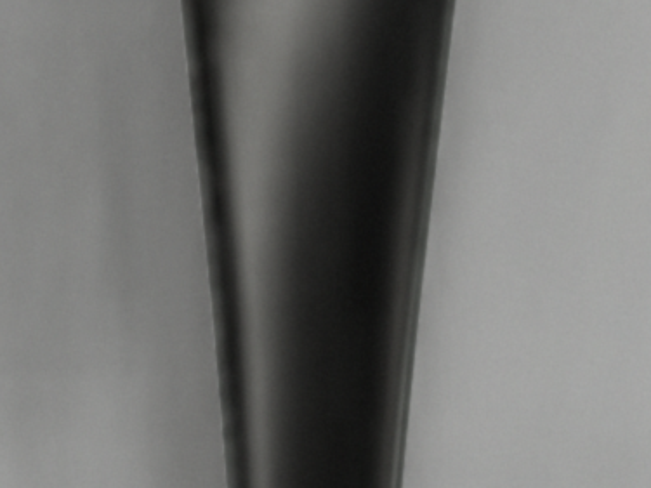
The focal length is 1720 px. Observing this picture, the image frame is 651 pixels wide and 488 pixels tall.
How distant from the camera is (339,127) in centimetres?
7.8

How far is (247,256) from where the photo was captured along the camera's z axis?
0.080 meters

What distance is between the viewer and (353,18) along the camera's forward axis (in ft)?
0.250

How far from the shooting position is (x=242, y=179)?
79mm

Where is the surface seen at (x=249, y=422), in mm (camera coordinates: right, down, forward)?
(-4, 9, 83)

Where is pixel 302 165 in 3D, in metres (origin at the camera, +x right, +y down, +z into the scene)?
(-0.001, -0.004, 0.078)

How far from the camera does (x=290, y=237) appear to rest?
80mm

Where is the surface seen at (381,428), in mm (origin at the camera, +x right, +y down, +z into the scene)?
(3, 9, 84)

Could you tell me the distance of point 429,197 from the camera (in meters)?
0.080

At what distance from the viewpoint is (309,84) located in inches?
3.03

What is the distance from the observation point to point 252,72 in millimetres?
77

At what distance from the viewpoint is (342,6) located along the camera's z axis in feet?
0.249

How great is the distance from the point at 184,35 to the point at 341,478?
0.023 m
